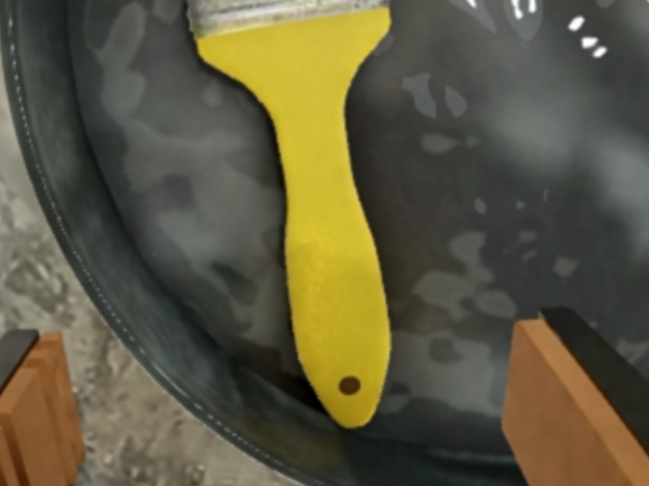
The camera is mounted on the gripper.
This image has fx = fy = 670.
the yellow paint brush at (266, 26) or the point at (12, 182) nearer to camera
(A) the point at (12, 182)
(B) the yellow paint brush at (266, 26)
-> (B) the yellow paint brush at (266, 26)
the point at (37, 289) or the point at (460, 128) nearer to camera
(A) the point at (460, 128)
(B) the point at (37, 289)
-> (A) the point at (460, 128)
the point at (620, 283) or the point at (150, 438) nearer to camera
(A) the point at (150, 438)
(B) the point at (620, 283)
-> (B) the point at (620, 283)
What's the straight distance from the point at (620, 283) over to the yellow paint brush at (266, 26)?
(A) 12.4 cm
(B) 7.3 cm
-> (A) 12.4 cm
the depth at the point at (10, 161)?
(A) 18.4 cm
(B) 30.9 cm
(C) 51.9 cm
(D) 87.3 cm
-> (A) 18.4 cm
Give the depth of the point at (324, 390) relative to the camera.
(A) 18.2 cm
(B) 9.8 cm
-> (A) 18.2 cm
